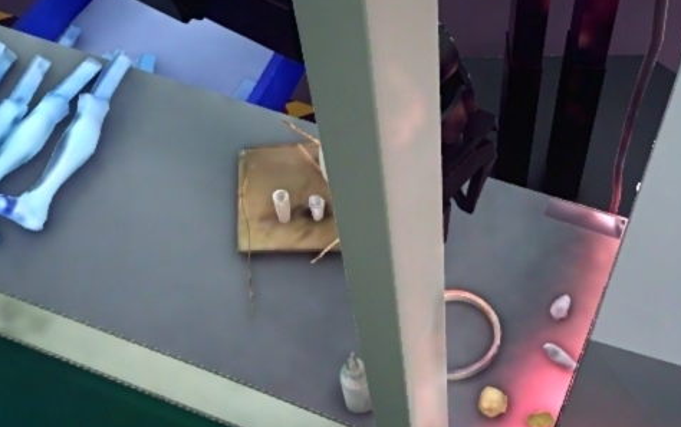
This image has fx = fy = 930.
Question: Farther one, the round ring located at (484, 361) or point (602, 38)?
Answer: point (602, 38)

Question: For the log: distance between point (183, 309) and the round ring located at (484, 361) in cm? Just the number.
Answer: 29.7

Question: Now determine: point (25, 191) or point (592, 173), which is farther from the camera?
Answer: point (592, 173)

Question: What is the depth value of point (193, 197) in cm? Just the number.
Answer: 99.2

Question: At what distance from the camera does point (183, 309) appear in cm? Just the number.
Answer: 92.1

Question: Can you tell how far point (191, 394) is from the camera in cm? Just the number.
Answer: 87.1

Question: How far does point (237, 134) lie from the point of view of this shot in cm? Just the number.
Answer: 103.2

